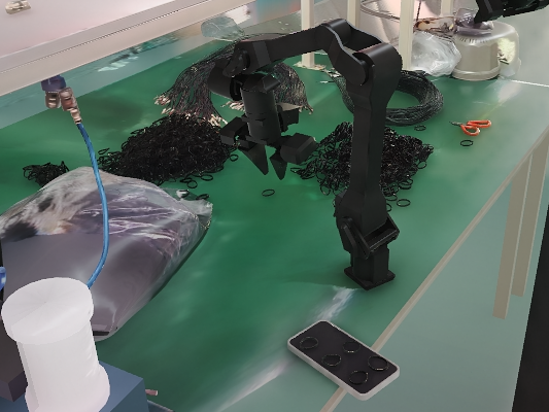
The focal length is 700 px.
**From the camera, how far is the blue air hose at pixel <105, 211>, in mm? Digits only.**
1089

**How far is the spot at pixel <93, 12> from me, looking through this camera, in mm? Digits only.**
1067

**Which one's nearer, the spot at pixel <55, 48> or the spot at pixel <89, 400>?**
spot at pixel <89, 400>

**The spot at pixel <523, 374> nearer to the lens than the phone at pixel <329, 331>?**
No.

**What's the distance from my viewpoint to the spot at pixel <371, 379>, in mm? Digits only.**
978

